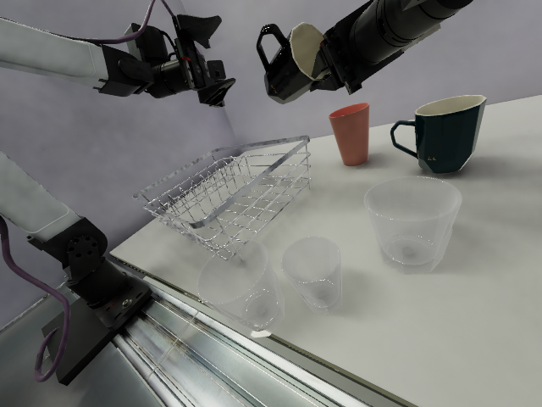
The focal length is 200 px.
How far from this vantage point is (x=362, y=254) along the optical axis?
0.276 meters

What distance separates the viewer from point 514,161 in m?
0.321

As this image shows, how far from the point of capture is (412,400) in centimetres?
15.3

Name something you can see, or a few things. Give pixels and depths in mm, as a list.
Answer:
- black mug (299, 63): 372 mm
- dark teal mug (456, 126): 296 mm
- small clear cup (317, 283): 185 mm
- pink cup (353, 151): 469 mm
- clear dish rack (210, 218): 274 mm

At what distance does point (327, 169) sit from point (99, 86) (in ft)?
1.670

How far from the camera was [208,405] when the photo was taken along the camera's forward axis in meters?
0.194

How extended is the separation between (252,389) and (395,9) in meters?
0.379

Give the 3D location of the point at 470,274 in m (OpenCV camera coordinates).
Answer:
(0.212, 0.075, 0.210)

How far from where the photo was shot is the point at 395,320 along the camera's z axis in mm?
199

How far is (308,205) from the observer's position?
42.2cm

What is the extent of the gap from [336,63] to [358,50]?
0.027m

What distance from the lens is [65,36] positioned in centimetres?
31.5

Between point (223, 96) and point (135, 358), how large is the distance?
46.9 cm

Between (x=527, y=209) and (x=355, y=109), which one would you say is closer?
(x=527, y=209)

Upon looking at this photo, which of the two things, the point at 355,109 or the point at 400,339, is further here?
the point at 355,109

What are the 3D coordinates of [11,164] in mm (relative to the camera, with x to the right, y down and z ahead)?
(-349, -53, 267)

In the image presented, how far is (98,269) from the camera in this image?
13.27 inches

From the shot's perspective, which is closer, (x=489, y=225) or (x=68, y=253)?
(x=489, y=225)
